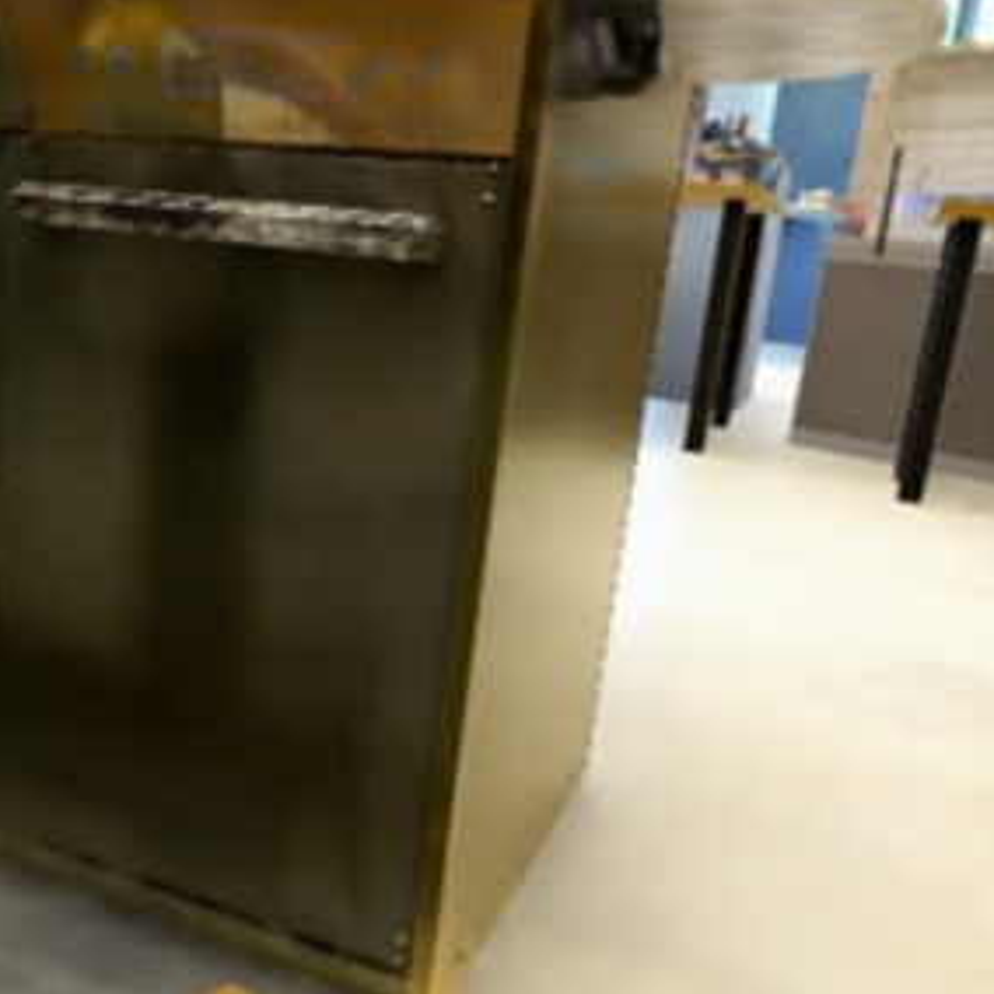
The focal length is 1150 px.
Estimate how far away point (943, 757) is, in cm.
108.8
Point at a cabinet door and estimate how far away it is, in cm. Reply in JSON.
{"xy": [323, 495], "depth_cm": 60.3}
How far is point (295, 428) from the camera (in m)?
0.603
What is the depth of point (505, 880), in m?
0.754
